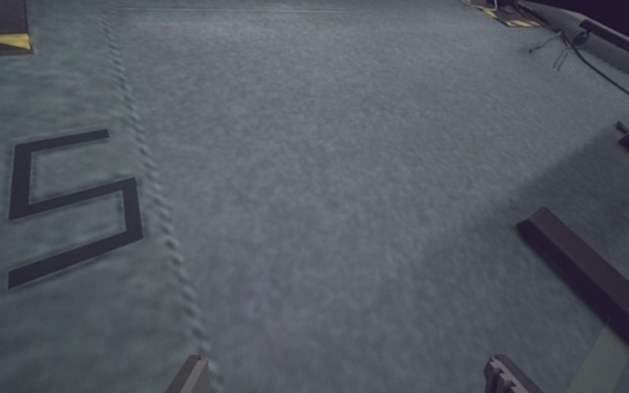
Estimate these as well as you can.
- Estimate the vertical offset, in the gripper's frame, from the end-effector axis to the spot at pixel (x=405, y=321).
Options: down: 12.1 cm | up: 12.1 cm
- down: 12.1 cm
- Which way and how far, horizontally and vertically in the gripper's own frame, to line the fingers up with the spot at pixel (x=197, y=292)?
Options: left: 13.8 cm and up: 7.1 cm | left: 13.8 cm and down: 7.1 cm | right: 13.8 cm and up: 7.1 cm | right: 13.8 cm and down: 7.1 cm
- left: 13.8 cm and down: 7.1 cm
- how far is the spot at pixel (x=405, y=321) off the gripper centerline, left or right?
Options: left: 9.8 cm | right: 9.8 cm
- right: 9.8 cm
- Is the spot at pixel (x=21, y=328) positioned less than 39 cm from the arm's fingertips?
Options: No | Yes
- Yes
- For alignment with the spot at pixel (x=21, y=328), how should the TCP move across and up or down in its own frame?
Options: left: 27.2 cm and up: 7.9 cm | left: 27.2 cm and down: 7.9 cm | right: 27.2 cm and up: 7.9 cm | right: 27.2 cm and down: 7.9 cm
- left: 27.2 cm and down: 7.9 cm
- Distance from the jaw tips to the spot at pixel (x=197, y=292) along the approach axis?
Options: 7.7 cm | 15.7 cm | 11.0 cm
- 15.7 cm
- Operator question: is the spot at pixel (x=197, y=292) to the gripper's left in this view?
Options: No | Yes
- Yes
